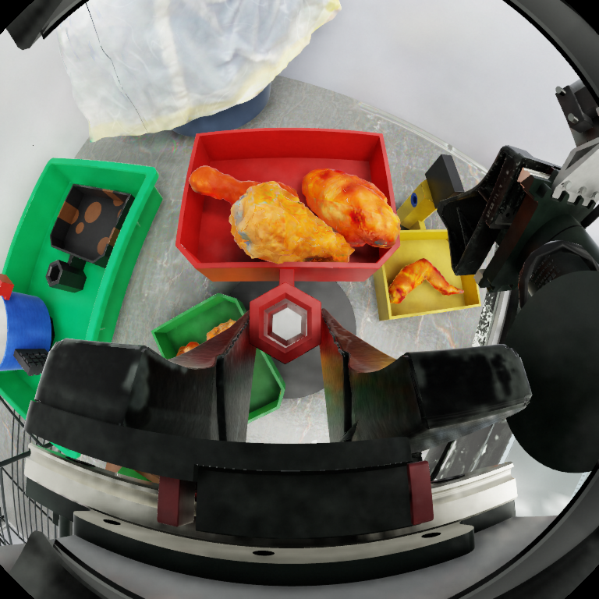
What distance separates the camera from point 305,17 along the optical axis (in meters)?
0.190

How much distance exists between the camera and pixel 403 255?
321 millimetres

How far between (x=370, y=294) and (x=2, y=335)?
1.743ft

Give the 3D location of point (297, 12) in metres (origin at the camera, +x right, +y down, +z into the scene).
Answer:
(-0.002, -0.296, 0.174)

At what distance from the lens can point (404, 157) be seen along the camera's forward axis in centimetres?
34.5

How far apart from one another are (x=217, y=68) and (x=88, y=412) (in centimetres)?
29.8

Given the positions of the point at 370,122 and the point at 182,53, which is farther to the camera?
the point at 370,122

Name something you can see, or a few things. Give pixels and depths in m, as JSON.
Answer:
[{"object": "golden brown fried chicken", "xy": [271, 222], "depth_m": 0.126}, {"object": "red orange chicken wing", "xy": [407, 281], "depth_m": 0.292}, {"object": "basket", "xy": [98, 213], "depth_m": 0.311}, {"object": "black wire rack", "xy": [12, 412], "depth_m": 0.214}]

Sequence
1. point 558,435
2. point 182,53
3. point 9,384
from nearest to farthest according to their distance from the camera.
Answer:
1. point 558,435
2. point 182,53
3. point 9,384

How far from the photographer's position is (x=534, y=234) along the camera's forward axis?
0.113 m

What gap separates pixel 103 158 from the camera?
1.082ft

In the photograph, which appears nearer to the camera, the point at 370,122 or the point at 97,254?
the point at 97,254

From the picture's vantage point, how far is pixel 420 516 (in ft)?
0.070

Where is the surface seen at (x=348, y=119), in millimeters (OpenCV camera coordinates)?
(74, -271, 351)

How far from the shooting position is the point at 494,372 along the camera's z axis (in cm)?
3.2

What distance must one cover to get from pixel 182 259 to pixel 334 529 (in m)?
0.335

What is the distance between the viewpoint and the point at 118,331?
299 mm

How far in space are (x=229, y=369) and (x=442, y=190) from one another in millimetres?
255
